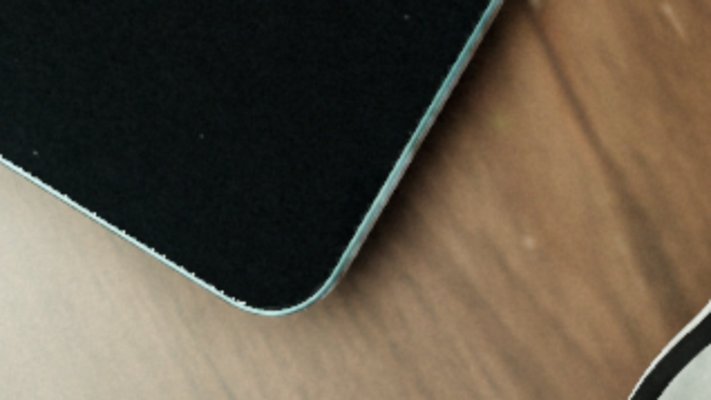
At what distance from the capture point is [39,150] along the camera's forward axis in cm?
24.9

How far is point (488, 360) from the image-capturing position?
0.252 metres

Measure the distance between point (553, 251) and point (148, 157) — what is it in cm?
6.3

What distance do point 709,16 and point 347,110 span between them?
0.178ft

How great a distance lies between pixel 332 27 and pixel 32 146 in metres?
0.050

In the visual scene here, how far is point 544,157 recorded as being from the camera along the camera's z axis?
0.247 meters

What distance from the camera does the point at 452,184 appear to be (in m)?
0.250

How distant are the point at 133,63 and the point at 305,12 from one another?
2.8cm

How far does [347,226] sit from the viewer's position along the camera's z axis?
0.242 m

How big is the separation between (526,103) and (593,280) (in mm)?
29

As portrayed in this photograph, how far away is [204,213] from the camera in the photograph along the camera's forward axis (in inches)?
9.65

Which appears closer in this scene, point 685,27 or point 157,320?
point 685,27

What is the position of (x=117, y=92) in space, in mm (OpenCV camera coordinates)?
(-36, -16, 246)

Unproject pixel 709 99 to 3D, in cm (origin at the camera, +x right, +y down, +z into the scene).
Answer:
(5.2, -1.5, 24.1)

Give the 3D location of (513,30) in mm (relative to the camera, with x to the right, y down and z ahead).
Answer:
(24, -25, 245)

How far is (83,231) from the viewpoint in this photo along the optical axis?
26.2 cm

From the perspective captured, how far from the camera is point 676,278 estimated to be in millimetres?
245

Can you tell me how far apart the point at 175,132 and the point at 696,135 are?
0.077m

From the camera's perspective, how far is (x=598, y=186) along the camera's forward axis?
24.6 cm
